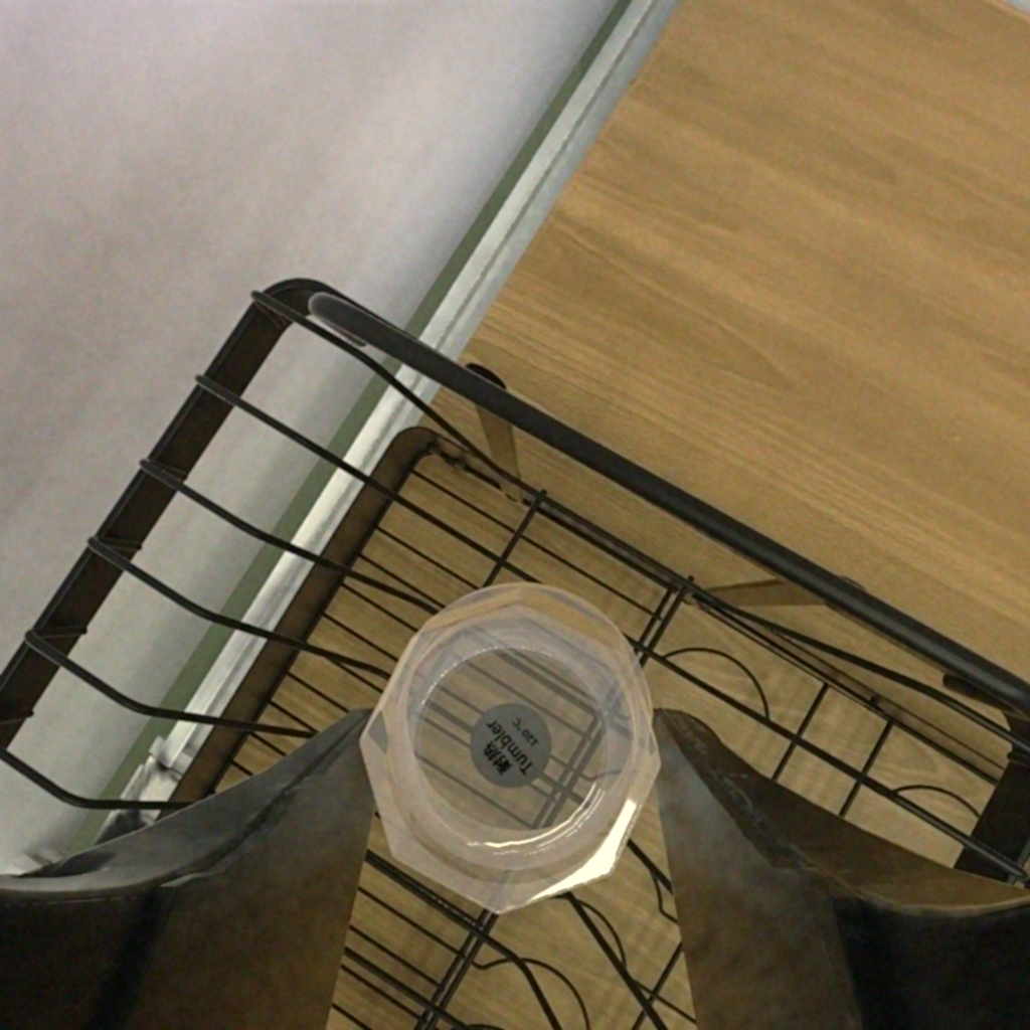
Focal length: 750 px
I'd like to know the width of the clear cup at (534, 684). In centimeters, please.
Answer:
roughly 4.4cm
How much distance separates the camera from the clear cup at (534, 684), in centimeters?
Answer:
About 12.7cm from the camera.
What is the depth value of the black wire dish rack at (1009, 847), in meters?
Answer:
Close to 0.154m.
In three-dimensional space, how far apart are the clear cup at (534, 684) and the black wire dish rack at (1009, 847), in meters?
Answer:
Somewhere around 0.110m.
